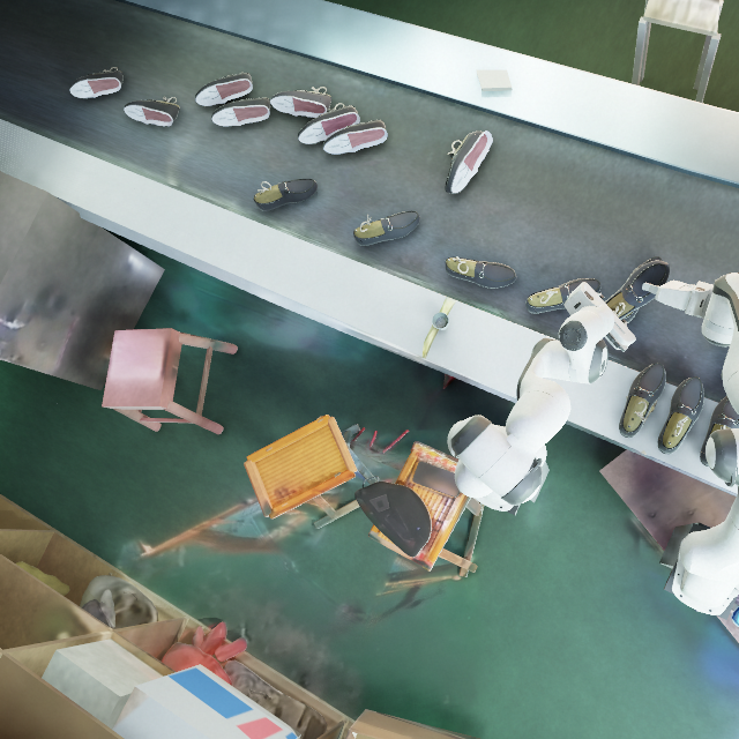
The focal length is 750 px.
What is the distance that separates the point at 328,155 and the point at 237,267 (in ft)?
1.739

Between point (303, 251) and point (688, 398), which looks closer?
point (688, 398)

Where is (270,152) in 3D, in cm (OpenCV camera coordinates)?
(-37.0, -81.2, 279.7)

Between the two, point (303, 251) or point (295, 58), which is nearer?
point (303, 251)

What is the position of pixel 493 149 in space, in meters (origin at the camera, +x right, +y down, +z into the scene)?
(0.426, -0.754, 2.556)

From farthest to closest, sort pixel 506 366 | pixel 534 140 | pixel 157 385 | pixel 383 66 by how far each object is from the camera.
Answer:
pixel 157 385 → pixel 383 66 → pixel 534 140 → pixel 506 366

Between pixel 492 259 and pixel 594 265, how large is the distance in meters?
0.324

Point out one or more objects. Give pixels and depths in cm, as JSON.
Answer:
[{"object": "pink stool", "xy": [144, 356], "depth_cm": 295.4}, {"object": "shoe", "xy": [375, 229], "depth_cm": 252.5}, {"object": "orange seat", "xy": [439, 513], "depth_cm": 253.5}]

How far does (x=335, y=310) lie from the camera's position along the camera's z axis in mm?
2543

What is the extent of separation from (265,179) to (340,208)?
33.3 centimetres

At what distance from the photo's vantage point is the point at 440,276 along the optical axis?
250.7 cm

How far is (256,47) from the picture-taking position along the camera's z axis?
292.2cm

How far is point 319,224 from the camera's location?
8.776ft

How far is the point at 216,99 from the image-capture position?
288.2cm

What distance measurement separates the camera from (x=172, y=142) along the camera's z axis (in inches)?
115.41

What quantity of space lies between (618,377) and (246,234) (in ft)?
4.523

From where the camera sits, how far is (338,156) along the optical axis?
271.5 cm

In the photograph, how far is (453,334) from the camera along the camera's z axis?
241.2 cm
